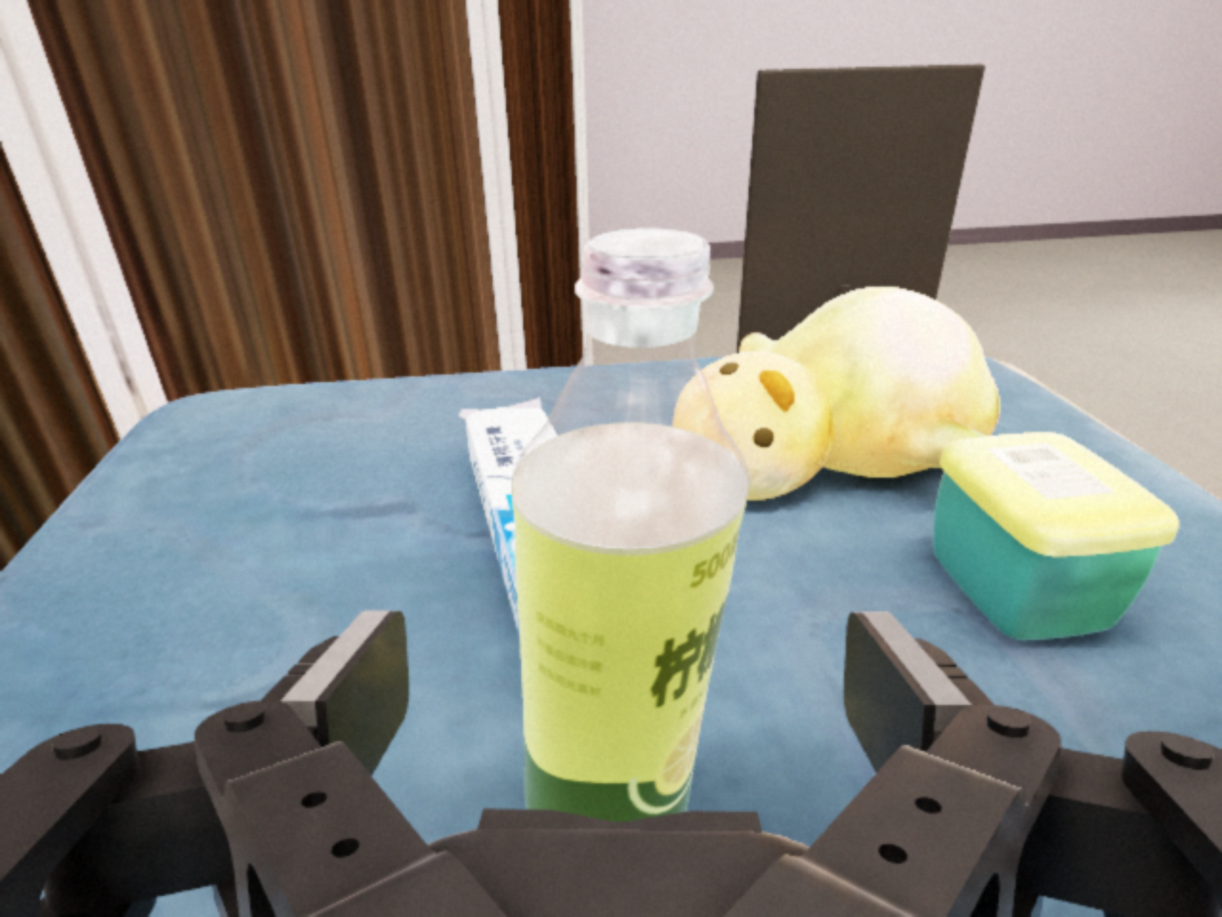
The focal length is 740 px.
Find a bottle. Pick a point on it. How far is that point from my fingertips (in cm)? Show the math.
Where the fingertips would meet: at (624, 644), depth ≈ 14.9 cm
Bottle: at (611, 723), depth ≈ 20.5 cm
Ahead = object depth − fingertip depth = 20.5 − 14.9 = 5.6 cm
Right of the fingertips ≈ -0.3 cm
Down from the fingertips ≈ 3.6 cm
Total distance = √(ahead² + right² + down²) = √(5.6² + (-0.3)² + 3.6²) = 6.7 cm
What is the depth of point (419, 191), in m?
1.032
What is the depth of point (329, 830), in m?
0.070
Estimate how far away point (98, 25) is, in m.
0.713
